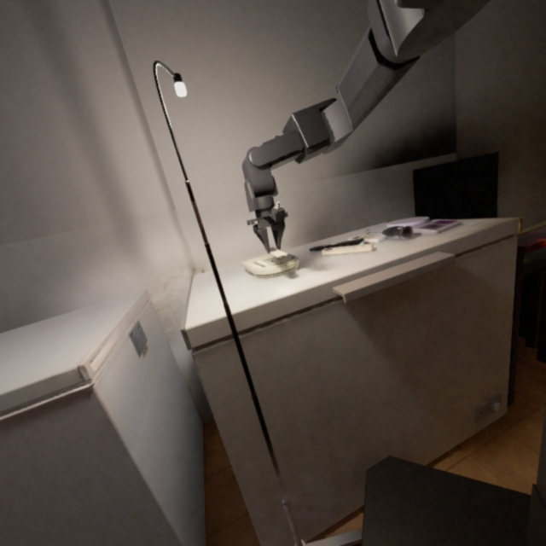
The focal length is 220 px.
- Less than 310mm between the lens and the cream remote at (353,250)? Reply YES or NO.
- NO
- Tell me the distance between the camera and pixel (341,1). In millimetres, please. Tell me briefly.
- 1120mm from the camera.
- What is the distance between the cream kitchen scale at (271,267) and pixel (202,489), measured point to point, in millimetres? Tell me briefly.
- Straight line: 939mm.
